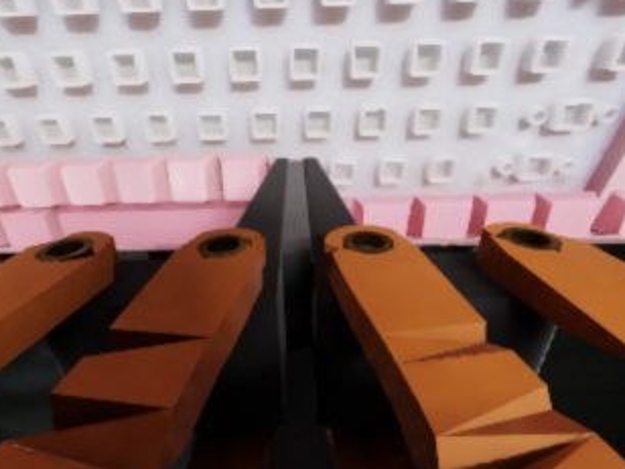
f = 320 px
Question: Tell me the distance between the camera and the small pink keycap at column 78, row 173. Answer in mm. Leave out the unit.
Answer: 109

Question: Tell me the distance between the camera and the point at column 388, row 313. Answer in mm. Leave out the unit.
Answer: 27

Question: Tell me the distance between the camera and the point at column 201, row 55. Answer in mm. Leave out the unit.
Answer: 101

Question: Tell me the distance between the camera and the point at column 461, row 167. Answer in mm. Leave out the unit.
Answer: 130

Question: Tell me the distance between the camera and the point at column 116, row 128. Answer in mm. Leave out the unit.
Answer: 108

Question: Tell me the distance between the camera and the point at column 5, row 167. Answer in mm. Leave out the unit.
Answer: 111

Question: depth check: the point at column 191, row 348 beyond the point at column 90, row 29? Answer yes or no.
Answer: no

